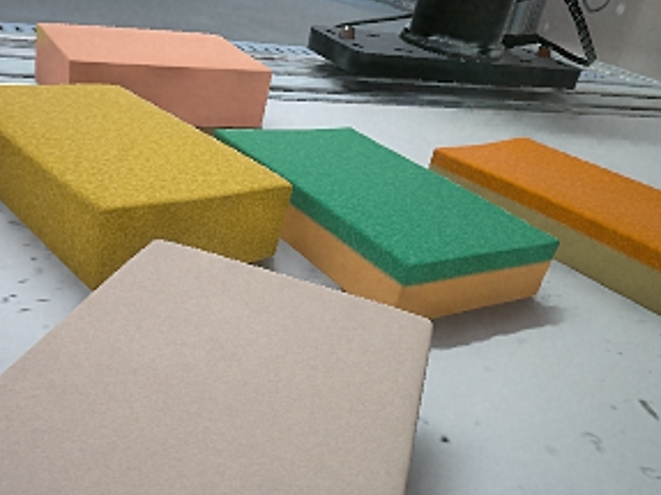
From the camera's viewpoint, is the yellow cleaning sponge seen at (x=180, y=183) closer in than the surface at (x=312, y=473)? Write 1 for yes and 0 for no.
0

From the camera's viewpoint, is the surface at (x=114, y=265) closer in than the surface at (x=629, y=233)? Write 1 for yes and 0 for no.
1

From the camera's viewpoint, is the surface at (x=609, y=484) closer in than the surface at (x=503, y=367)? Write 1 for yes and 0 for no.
1

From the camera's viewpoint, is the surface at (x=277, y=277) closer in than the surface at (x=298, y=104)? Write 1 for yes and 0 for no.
1

